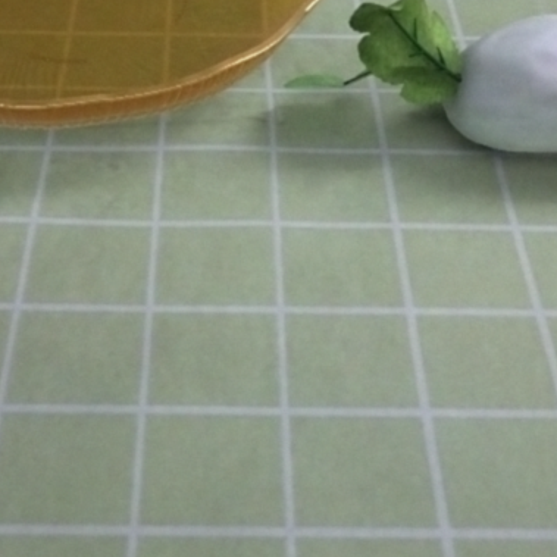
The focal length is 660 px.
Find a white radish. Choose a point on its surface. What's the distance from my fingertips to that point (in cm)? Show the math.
Where the fingertips would meet: pixel (207, 406), depth ≈ 8.2 cm
White radish: pixel (519, 96), depth ≈ 24.1 cm
Forward = object depth - fingertip depth = 24.1 - 8.2 = 15.9 cm
Right of the fingertips ≈ 11.2 cm
Down from the fingertips ≈ -9.3 cm
Straight-line distance = sqrt(forward^2 + right^2 + down^2) = sqrt(15.9^2 + 11.2^2 + (-9.3)^2) = 21.6 cm
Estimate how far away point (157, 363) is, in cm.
22.8
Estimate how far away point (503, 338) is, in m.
0.23
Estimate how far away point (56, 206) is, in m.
0.26
